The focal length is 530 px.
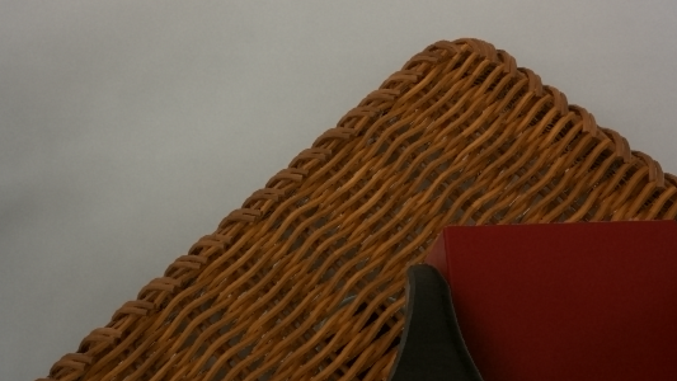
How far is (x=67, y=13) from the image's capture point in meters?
0.33

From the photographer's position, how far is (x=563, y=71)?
29.1 cm

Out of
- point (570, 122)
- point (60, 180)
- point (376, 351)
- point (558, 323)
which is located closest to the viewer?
point (558, 323)

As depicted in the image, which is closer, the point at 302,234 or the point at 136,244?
the point at 302,234

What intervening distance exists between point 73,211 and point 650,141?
29.8 cm

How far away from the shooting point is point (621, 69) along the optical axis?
290 mm

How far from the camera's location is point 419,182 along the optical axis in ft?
0.65

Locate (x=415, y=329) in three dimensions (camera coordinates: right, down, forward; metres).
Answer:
(0.012, 0.022, 0.085)

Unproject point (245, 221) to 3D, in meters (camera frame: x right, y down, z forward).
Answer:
(-0.034, 0.011, 0.195)

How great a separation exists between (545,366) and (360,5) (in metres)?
0.26

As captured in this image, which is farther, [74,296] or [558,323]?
[74,296]

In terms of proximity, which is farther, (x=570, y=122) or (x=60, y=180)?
(x=60, y=180)

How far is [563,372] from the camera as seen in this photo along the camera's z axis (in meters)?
0.10

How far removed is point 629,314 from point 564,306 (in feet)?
0.04

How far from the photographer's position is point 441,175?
0.20 m

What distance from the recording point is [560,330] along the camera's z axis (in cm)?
10.1

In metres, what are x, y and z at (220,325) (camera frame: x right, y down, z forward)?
(-0.040, 0.046, 0.180)

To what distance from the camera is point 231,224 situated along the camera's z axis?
0.654 ft

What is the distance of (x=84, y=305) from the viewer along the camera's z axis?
25.5cm

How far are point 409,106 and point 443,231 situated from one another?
112mm

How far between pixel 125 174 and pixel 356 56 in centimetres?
14.2

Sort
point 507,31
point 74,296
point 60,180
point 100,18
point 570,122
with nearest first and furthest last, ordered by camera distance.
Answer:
point 570,122
point 74,296
point 60,180
point 507,31
point 100,18

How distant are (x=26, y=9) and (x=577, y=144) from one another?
32.7 centimetres
